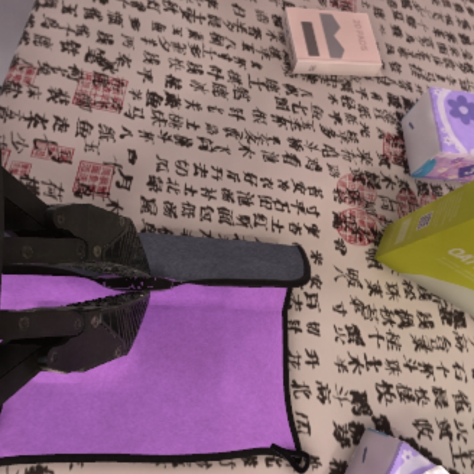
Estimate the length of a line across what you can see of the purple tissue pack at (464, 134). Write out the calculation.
Physical span ≈ 11.0 cm
Opposite edges: (461, 181), (467, 92)
Span in pixels = √((467 − 461)² + (181 − 92)²) = 89 px
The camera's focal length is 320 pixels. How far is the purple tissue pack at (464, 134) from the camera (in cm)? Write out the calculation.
Distance = focal length × physical span / span in pixels = 320 × 11.0 / 89 = 39.6 cm
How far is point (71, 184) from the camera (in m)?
0.34
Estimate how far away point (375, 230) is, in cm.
39.4
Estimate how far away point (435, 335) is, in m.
0.37
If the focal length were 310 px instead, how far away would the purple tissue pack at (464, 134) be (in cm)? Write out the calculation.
Distance = focal length × physical span / span in pixels = 310 × 11.0 / 89 = 38.3 cm
